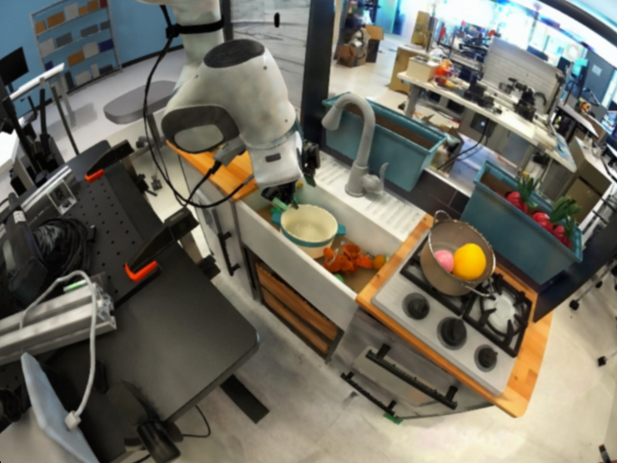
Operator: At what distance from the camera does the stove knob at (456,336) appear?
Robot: Approximately 344 mm.
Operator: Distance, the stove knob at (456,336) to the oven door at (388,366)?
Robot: Approximately 127 mm.
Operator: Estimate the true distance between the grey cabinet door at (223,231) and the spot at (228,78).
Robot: Approximately 558 mm.
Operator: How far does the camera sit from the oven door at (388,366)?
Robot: Approximately 403 mm.
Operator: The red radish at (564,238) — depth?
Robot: Approximately 324 mm.
